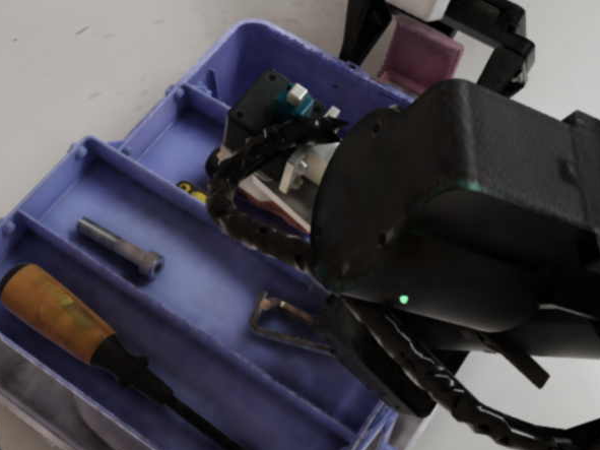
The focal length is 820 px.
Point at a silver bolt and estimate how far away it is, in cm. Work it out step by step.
Pixel: (136, 255)
Endpoints: (78, 220), (161, 270)
Size in the image = sqrt((161 - 78)**2 + (270 - 220)**2) = 97 px
Physical size ~ 5.7 cm
Distance from the camera = focal length * physical size / size in the image = 820 * 5.7 / 97 = 48.2 cm
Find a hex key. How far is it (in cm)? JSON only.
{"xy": [305, 342], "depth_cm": 43.4}
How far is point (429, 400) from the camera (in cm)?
35.0
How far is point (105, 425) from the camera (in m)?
0.519
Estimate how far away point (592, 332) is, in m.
0.256
